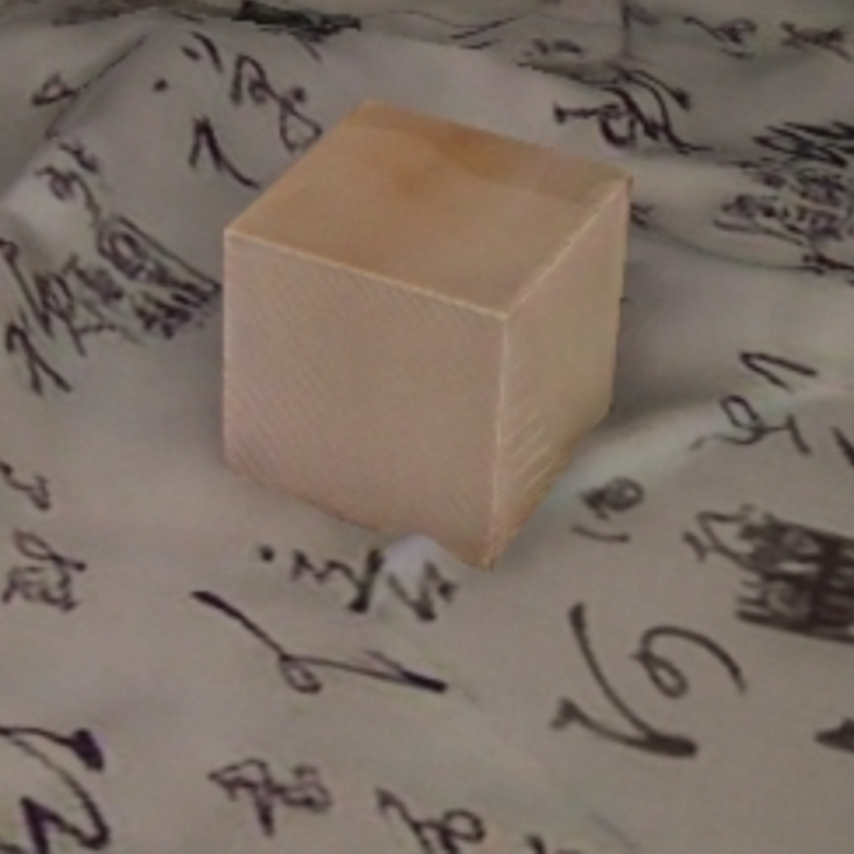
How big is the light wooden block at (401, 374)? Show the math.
Actual size ≈ 8.2 cm
Edge pixels: (360, 524), (470, 126)
Size in the image = sqrt((470 - 360)^2 + (524 - 126)^2) = 413 px
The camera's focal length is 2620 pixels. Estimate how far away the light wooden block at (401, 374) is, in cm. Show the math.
Distance = focal length * actual size / size in the image = 2620 * 8.2 / 413 = 52.0 cm
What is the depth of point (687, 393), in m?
0.548
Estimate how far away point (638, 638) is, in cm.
48.4
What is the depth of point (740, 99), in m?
0.654
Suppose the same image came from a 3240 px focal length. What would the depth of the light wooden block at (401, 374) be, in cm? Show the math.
Distance = focal length * actual size / size in the image = 3240 * 8.2 / 413 = 64.3 cm
